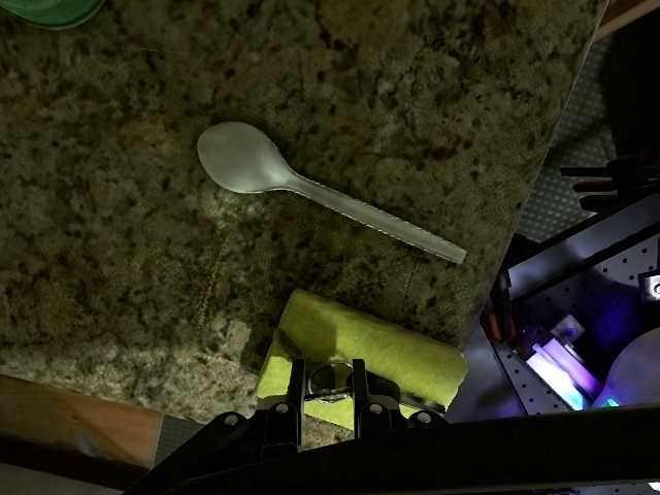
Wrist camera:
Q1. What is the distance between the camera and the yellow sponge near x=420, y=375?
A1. Close to 20.5 cm.

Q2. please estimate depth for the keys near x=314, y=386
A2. Estimated at 20.0 cm.

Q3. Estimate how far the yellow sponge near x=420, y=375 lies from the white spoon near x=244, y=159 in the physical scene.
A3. Just about 15.9 cm.

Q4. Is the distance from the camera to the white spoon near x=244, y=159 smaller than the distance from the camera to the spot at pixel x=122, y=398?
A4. yep

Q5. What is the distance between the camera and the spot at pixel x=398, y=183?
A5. Looks like 20.1 cm.

